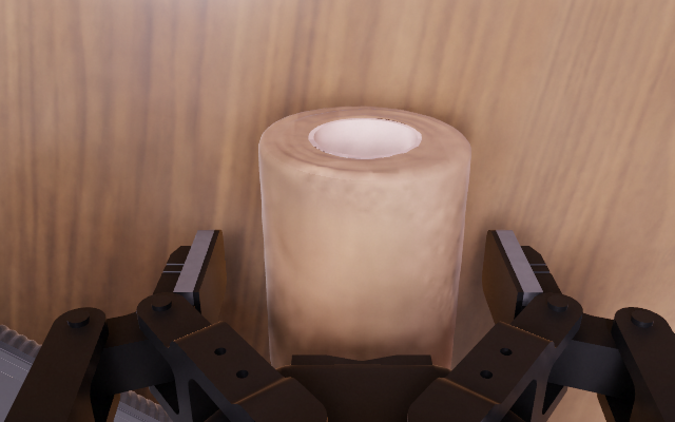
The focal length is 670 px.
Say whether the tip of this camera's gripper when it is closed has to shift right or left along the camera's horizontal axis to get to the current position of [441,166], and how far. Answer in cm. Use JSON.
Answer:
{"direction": "right", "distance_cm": 2.1}

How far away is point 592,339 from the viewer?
0.16m

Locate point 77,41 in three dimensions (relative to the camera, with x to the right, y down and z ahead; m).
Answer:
(-0.079, -0.052, 0.203)

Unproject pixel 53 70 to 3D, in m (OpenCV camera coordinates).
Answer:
(-0.088, -0.044, 0.207)

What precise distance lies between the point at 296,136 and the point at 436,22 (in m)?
0.06

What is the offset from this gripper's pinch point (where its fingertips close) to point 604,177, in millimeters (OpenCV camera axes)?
(84, -23, 11)

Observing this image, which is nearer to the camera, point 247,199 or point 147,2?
point 147,2

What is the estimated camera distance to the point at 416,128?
191 mm

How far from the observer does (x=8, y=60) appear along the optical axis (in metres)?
0.21

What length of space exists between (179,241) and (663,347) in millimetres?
155

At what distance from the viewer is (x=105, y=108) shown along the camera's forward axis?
21.3 cm

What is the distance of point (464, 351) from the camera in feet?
0.84

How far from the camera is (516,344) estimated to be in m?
0.14

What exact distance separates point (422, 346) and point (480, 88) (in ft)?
0.27

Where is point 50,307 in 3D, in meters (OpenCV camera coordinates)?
(-0.106, 0.036, 0.247)

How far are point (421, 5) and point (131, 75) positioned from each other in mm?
92

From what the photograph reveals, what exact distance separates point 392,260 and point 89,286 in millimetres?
129

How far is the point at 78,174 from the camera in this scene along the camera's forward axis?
22.3cm

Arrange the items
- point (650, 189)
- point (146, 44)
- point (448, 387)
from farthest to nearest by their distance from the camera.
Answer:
point (650, 189) > point (146, 44) > point (448, 387)

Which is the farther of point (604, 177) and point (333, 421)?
point (604, 177)

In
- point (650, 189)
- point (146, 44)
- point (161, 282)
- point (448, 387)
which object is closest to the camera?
point (448, 387)

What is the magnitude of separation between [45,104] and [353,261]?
0.379 ft

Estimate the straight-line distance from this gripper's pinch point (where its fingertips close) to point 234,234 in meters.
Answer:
0.05

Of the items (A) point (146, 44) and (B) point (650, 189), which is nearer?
(A) point (146, 44)

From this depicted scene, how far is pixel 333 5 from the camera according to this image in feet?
0.65

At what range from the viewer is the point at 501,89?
210 millimetres

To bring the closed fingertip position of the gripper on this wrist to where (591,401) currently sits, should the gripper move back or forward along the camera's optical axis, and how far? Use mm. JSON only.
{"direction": "forward", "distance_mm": 55}
